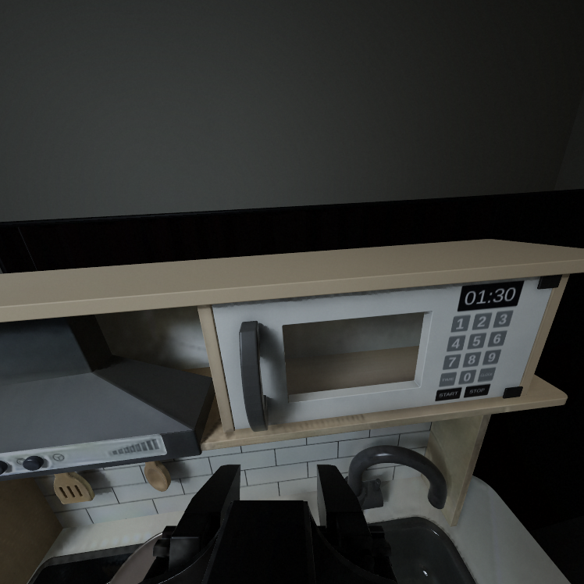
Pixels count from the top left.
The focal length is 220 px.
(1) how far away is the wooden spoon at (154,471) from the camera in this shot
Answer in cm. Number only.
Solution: 30.9
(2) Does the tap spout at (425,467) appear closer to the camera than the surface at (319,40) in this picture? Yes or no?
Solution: Yes
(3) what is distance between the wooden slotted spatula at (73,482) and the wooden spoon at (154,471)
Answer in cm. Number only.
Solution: 10.3
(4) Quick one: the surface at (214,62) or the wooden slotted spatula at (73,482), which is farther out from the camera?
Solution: surface at (214,62)
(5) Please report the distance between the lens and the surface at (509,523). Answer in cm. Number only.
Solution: 32.9
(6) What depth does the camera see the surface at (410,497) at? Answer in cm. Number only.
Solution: 36.5
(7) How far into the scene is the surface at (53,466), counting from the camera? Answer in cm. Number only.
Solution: 18.0
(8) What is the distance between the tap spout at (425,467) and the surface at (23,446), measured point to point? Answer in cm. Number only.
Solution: 41.0
